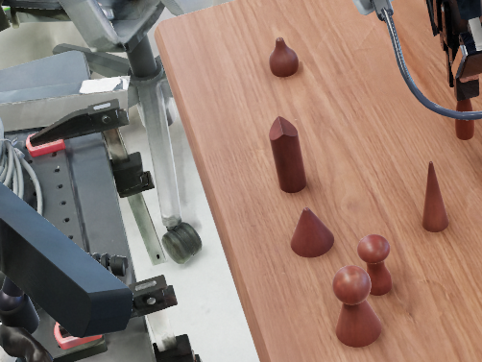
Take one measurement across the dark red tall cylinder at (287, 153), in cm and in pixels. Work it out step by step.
Physical span ≈ 2.6 cm
Opposite edges: (273, 157), (301, 151)
Span in pixels = √((301 - 273)² + (157 - 151)²) = 29 px
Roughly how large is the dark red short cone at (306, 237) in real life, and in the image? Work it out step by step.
Physical span ≈ 3.8 cm
Opposite edges: (293, 251), (323, 222)
Span in pixels = √((323 - 293)² + (251 - 222)²) = 42 px
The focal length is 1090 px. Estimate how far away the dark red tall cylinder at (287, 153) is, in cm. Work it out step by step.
Depth = focal length · physical span / span in pixels = 1090 · 2.6 / 29 = 97.7 cm
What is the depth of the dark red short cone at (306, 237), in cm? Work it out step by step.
Depth = focal length · physical span / span in pixels = 1090 · 3.8 / 42 = 98.6 cm
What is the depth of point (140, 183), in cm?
119.7
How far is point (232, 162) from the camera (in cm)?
108.5
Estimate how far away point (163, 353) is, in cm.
99.7
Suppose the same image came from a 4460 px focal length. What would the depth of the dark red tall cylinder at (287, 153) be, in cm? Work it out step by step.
Depth = focal length · physical span / span in pixels = 4460 · 2.6 / 29 = 399.9 cm
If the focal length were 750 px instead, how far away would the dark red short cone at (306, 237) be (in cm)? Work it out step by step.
Depth = focal length · physical span / span in pixels = 750 · 3.8 / 42 = 67.9 cm
